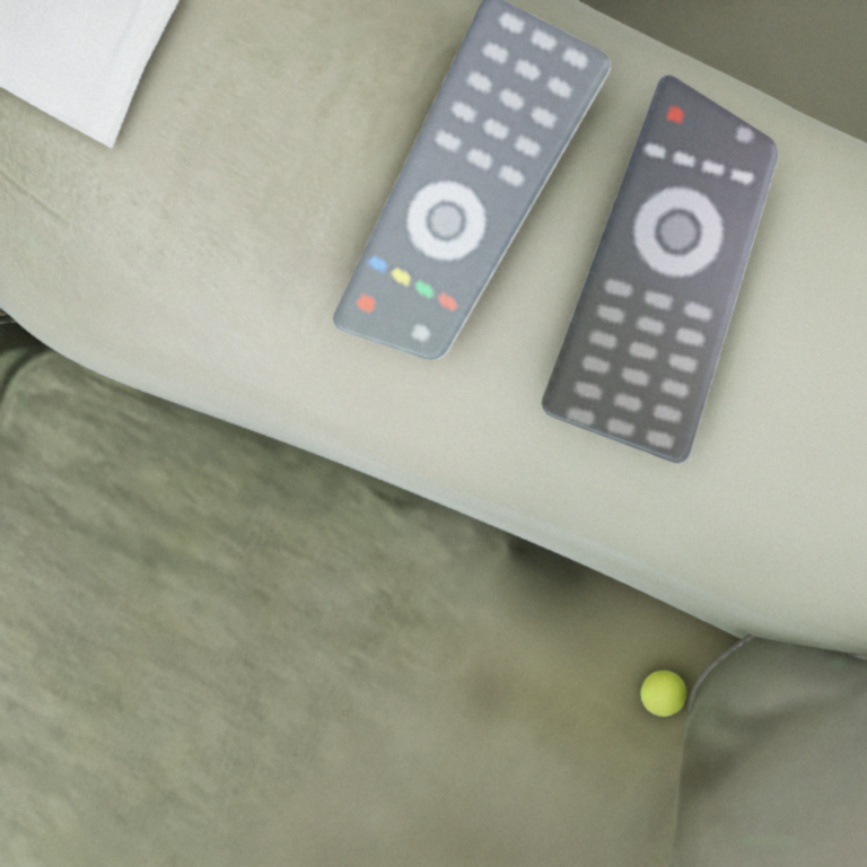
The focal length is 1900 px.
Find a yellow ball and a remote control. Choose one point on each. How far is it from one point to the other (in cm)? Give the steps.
Yellow ball: pixel (660, 699), depth ≈ 126.4 cm
Remote control: pixel (649, 400), depth ≈ 99.1 cm
Difference in the image plane ≈ 19.5 cm
Depth difference = 126.4 - 99.1 = 27.3 cm
Distance = sqrt(difference in the image plane^2 + depth difference^2) = sqrt(19.5^2 + 27.3^2) = 33.5 cm
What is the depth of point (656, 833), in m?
1.288
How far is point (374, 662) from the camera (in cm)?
127.4
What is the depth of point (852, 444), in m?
1.018
